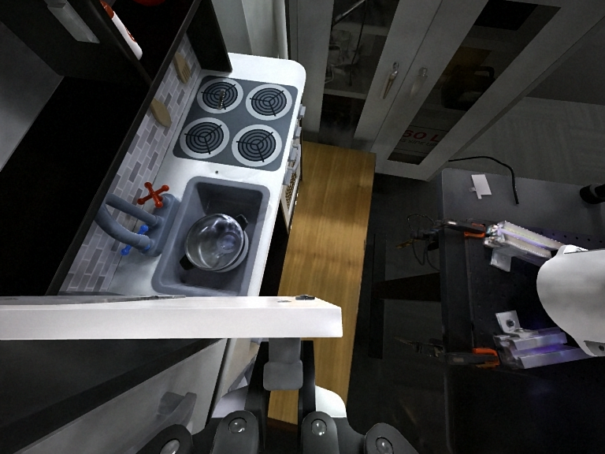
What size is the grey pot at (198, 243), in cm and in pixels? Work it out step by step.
Actual size ≈ 12.9 cm
Opposite edges: (185, 241), (248, 244)
Size in the image = √((248 - 185)² + (244 - 241)²) = 63 px
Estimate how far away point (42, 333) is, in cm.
6.5
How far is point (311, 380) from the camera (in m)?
0.09
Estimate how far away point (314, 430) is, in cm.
7.1
